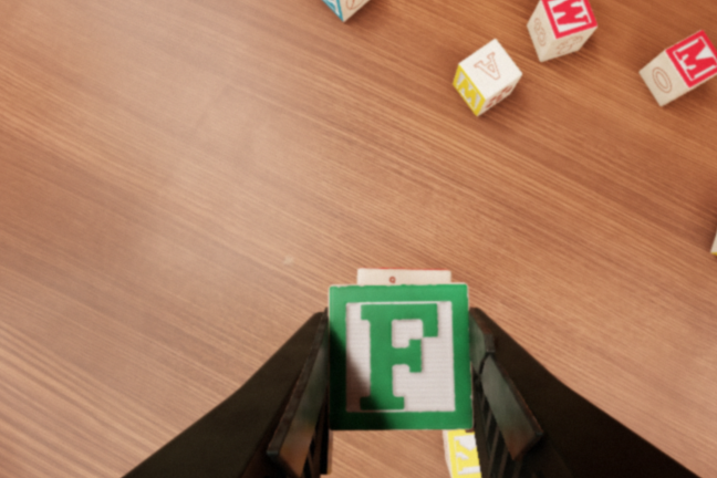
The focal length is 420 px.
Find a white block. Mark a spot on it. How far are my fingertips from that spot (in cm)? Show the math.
Where the fingertips would meet: at (399, 334), depth ≈ 9.8 cm
White block: at (482, 89), depth ≈ 27.1 cm
Forward = object depth - fingertip depth = 27.1 - 9.8 = 17.3 cm
Right of the fingertips ≈ 5.7 cm
Down from the fingertips ≈ -11.8 cm
Total distance = √(forward² + right² + down²) = √(17.3² + 5.7² + (-11.8)²) = 21.7 cm
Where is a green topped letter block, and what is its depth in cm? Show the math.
Location: (378, 378)
Opposite edges: (400, 283), (400, 430)
Apparent size = 430 - 283 = 147 px
Physical size ≈ 3.0 cm
Distance = focal length · physical size / apparent size = 420 · 3.0 / 147 = 8.6 cm
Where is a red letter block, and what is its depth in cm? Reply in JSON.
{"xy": [564, 16], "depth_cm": 27.7}
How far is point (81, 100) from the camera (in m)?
0.30
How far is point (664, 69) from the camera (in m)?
0.28
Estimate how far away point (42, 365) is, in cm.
28.9
